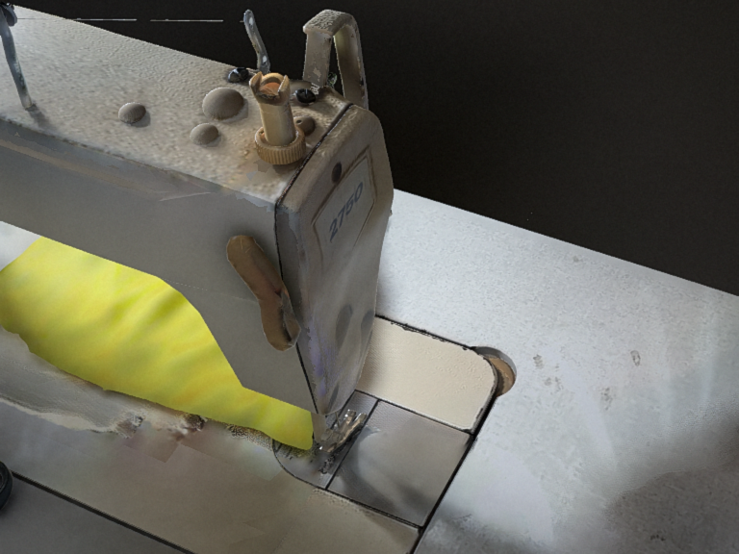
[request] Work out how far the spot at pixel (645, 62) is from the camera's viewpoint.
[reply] 2080 mm.
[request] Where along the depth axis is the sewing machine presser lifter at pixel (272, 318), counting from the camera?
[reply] 500 mm.
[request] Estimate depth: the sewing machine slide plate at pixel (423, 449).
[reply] 660 mm.
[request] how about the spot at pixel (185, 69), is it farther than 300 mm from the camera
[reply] Yep.
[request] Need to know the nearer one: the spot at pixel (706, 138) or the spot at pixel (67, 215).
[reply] The spot at pixel (67, 215).
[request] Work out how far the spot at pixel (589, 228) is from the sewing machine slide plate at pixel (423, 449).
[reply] 1218 mm.
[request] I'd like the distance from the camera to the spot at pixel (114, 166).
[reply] 500 mm.
